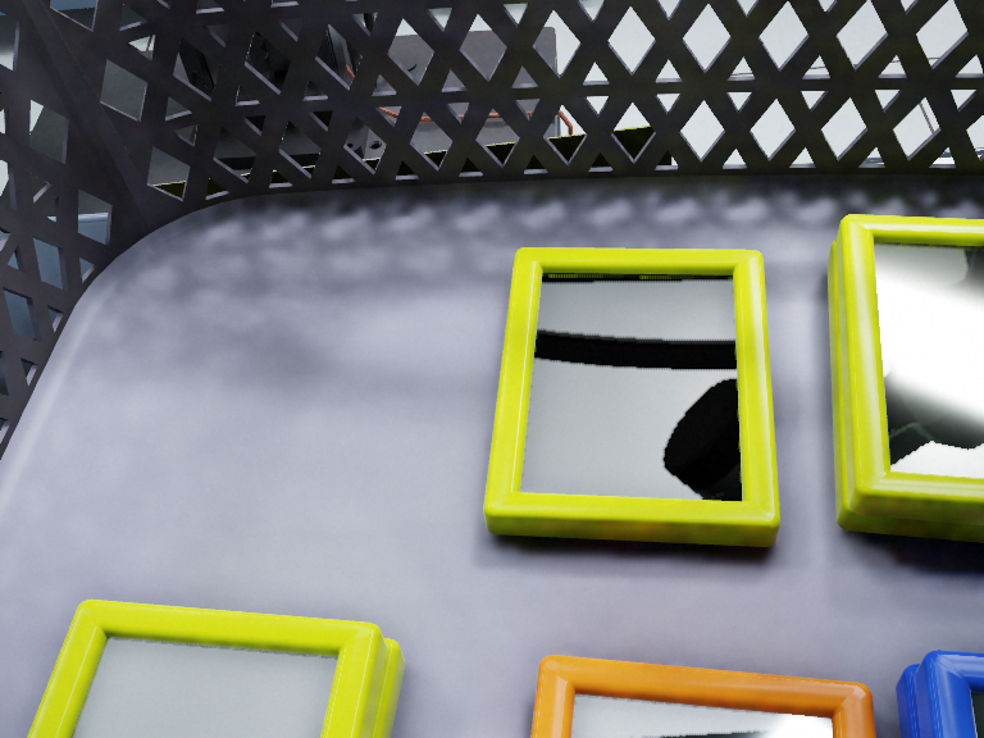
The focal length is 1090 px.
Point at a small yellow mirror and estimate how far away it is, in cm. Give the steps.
Position in the image: (643, 338)
Endpoints: (497, 392), (772, 398)
Size in pixels = sqrt((772 - 497)^2 + (398 - 392)^2) = 275 px
Real size: about 4.1 cm
Depth = focal length * real size / size in pixels = 1090 * 4.1 / 275 = 16.3 cm
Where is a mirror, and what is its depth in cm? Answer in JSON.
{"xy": [387, 688], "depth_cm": 13.9}
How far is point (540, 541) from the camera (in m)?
0.157
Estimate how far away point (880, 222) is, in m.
0.172
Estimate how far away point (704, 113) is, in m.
1.597
